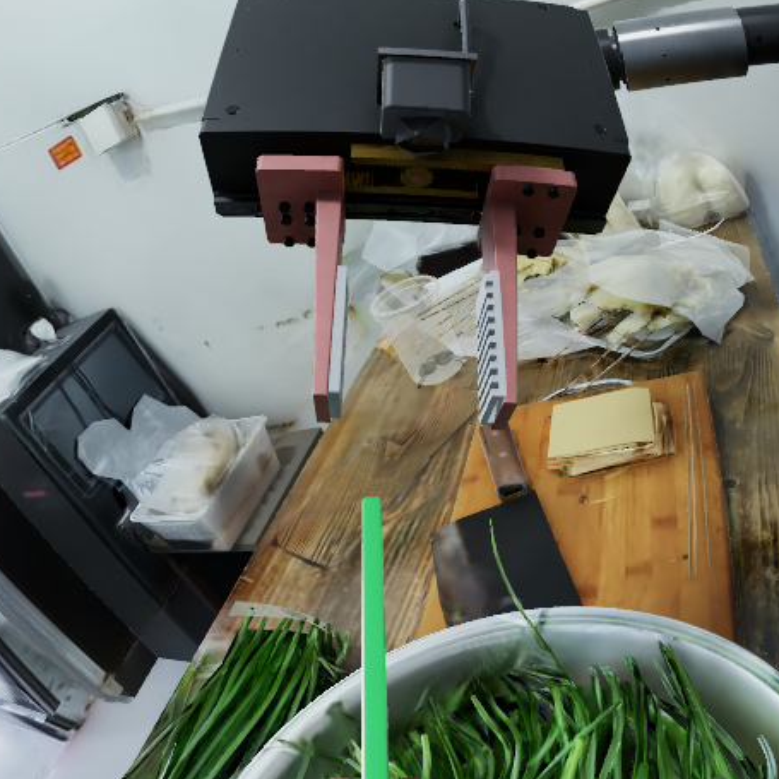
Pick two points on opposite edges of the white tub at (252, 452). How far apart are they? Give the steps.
Actual size ~ 31.7 cm
Edge pixels: (166, 543), (273, 447)
Apparent size = sqrt((273 - 166)**2 + (543 - 447)**2) = 144 px
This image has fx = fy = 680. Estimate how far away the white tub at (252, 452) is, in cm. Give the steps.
Depth = focal length * actual size / apparent size = 680 * 31.7 / 144 = 149.7 cm
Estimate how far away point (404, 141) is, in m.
0.182
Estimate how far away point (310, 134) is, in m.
0.200
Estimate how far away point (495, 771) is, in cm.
36.9
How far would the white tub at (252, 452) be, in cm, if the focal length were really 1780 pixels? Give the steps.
Depth = focal length * actual size / apparent size = 1780 * 31.7 / 144 = 391.8 cm
